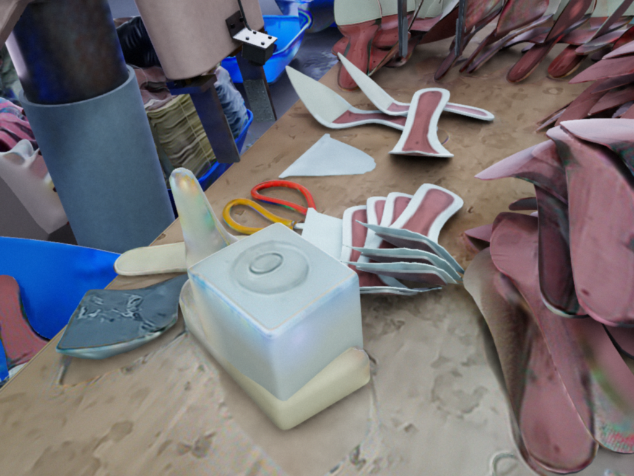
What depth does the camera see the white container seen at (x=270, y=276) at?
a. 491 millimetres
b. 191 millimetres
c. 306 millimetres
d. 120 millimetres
a

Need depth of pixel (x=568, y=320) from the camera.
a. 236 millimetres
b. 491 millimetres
b

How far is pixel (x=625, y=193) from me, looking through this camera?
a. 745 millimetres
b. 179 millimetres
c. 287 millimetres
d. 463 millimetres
d

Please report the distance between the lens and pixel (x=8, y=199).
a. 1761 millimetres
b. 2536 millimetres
a

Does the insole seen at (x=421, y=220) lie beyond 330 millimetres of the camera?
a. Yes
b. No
a

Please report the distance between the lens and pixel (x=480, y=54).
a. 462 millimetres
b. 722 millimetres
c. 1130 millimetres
c

